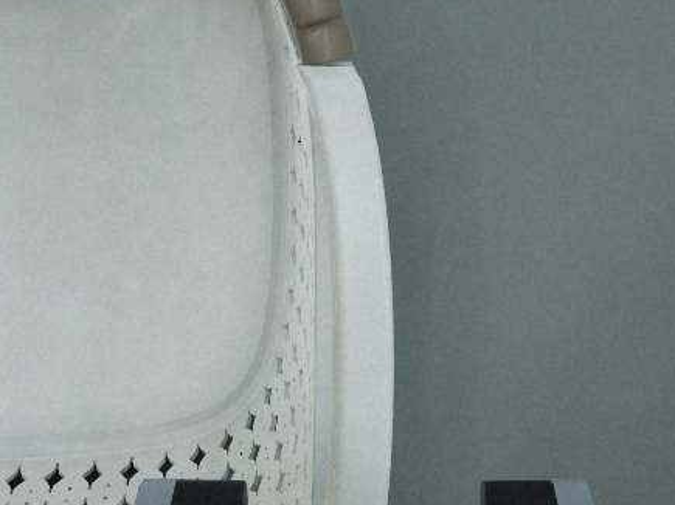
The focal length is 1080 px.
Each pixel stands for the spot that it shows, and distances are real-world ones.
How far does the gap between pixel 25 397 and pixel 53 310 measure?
3.4 centimetres

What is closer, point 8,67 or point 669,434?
point 8,67

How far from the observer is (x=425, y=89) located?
12.91 inches

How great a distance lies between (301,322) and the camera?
1.017 feet

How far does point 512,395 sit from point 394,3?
13.3cm

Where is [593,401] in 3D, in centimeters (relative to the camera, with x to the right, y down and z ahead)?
(8.5, 5.0, 35.8)

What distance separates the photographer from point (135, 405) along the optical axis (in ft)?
1.17

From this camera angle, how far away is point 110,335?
0.35 meters

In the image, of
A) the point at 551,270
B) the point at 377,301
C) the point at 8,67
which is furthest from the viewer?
the point at 551,270

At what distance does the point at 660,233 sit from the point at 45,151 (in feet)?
0.63

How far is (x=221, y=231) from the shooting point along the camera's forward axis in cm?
33.8

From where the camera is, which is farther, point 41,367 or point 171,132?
point 41,367

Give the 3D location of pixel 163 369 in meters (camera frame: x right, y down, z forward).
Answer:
(-0.056, 0.038, 0.352)

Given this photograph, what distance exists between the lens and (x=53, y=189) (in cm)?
33.2

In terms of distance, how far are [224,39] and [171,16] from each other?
17 millimetres

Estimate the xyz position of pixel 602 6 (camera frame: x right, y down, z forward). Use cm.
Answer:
(7.8, -7.3, 32.0)

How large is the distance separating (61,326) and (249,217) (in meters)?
0.07

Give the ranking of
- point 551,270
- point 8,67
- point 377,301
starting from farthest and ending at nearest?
point 551,270
point 8,67
point 377,301

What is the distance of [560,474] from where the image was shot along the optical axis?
1.203 ft

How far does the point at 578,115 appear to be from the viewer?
33.0 centimetres

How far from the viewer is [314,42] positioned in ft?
0.57
